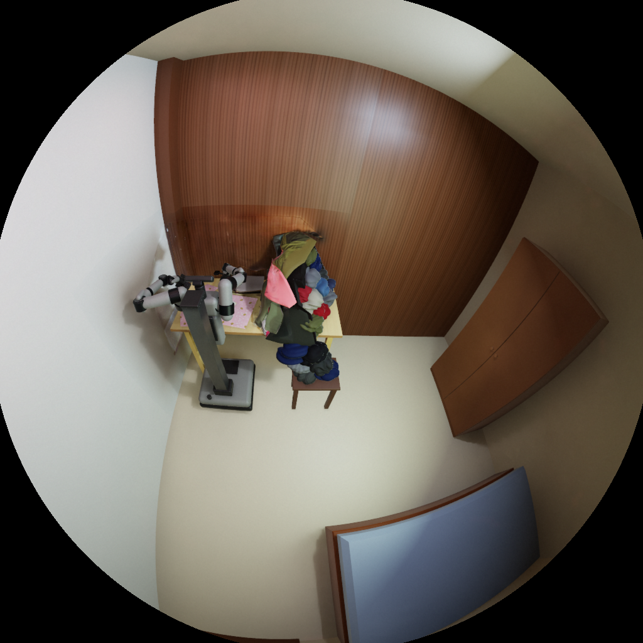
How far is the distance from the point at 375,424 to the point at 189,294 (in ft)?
6.242

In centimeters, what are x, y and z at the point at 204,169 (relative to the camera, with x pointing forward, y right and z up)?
(124.0, -84.3, 109.7)

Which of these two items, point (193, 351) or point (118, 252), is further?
point (193, 351)

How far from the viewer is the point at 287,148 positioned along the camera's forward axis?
1237 millimetres

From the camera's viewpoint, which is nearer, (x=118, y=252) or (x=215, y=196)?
(x=118, y=252)

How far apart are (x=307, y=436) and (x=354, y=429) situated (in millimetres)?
441

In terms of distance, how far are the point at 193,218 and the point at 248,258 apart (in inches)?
23.49

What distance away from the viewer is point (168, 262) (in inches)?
61.13

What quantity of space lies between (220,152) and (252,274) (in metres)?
1.104

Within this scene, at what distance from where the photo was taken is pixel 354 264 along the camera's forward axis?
2005 mm

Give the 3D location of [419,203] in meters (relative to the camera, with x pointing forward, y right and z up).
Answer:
(1.597, 0.806, 0.972)

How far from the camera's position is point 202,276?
44.47 inches

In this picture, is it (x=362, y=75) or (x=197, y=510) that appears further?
(x=197, y=510)

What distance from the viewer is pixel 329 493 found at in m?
1.495

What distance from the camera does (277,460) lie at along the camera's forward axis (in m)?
1.638

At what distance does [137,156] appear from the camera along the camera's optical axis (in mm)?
807

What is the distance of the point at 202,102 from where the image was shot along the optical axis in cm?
86.3
